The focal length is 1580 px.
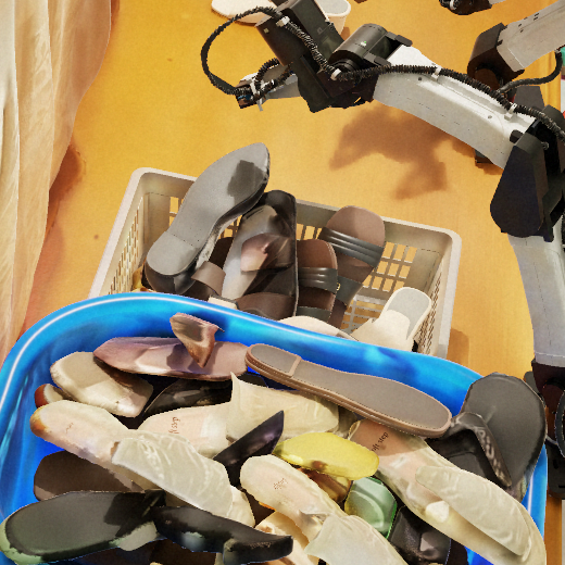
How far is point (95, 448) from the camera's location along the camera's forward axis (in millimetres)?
1685

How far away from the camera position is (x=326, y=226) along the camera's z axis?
208.2cm

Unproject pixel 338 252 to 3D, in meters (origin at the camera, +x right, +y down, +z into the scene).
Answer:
(0.074, -0.039, 2.079)

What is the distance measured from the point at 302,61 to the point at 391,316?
0.360 m

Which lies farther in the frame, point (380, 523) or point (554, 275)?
point (554, 275)

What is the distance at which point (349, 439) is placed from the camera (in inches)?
69.01

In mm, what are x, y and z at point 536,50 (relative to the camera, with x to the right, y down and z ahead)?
(373, -341, 2330)

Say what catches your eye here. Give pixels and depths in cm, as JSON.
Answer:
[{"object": "cream mule", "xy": [494, 523], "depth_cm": 163.3}, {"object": "black shoe", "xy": [192, 537], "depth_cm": 159.9}]

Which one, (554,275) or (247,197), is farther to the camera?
(247,197)

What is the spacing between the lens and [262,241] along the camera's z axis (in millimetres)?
2033

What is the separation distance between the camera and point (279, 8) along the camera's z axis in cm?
188.1

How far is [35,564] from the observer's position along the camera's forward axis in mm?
1561

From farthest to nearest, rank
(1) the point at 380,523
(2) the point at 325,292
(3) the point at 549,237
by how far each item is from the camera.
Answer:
(2) the point at 325,292, (3) the point at 549,237, (1) the point at 380,523

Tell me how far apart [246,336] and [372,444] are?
0.202 metres

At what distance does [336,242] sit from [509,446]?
0.432 metres

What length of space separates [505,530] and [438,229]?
1.880 ft

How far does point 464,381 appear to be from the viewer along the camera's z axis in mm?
1814

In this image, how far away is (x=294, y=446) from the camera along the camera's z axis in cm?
170.2
